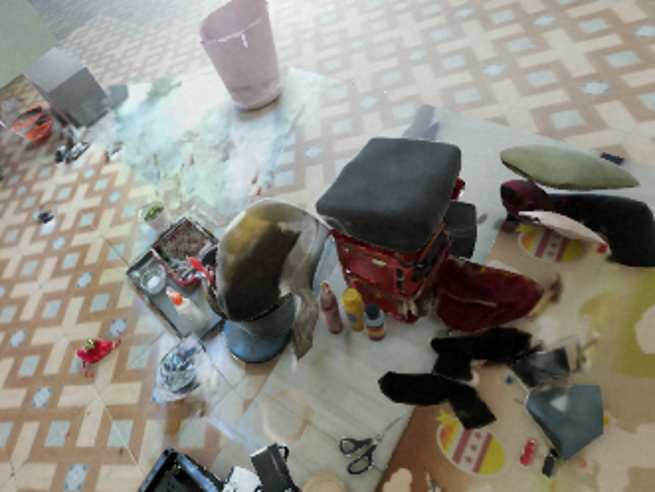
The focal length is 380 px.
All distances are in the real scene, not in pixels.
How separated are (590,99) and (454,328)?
1.16 meters

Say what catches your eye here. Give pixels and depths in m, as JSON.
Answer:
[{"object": "crumpled plastic bag", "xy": [183, 374], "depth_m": 1.173}, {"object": "black laundry", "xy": [519, 346], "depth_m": 1.180}, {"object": "maroon bag", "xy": [473, 309], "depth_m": 1.200}]

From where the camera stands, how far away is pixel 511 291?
3.981 ft

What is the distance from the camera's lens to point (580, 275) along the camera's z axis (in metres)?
1.31

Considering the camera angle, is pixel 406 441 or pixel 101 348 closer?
pixel 406 441

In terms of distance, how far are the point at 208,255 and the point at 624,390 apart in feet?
4.30

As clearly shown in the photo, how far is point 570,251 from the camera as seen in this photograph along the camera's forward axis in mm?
1363

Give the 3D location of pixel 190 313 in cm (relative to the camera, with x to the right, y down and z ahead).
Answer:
(-50.9, 25.2, 130.6)

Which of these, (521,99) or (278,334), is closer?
(278,334)

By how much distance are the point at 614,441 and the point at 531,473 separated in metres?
0.21

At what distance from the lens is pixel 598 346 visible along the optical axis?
118.2 centimetres

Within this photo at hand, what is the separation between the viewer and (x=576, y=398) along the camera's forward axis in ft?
3.47

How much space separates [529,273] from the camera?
4.396ft

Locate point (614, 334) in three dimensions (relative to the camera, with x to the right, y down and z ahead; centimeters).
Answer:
(75.6, 25.4, 119.5)

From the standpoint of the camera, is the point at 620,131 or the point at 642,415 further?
the point at 620,131

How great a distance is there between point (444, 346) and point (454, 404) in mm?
164

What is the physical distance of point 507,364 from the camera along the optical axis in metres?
1.18

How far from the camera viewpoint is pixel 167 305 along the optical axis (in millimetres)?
1499
